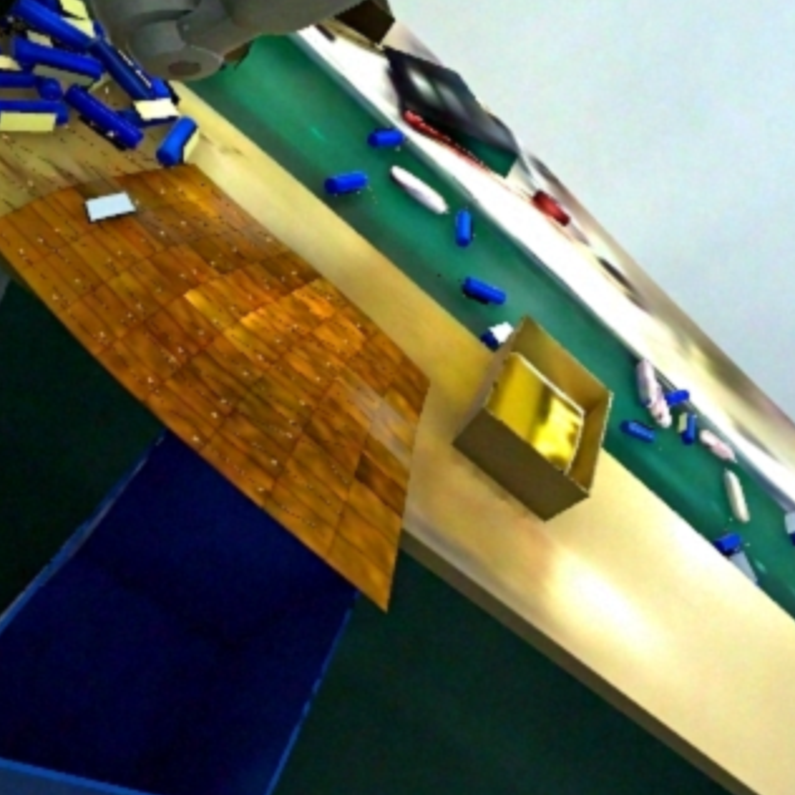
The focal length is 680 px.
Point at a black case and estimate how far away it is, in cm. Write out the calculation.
Position in the image: (421, 96)
Opposite edges: (386, 45), (510, 169)
Apparent size = sqrt((510 - 386)^2 + (169 - 45)^2) = 175 px
True size: about 27.4 cm
Distance = focal length * true size / apparent size = 680 * 27.4 / 175 = 106.5 cm
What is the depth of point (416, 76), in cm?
107.8
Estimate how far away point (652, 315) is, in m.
1.309
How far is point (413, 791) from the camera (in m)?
1.296
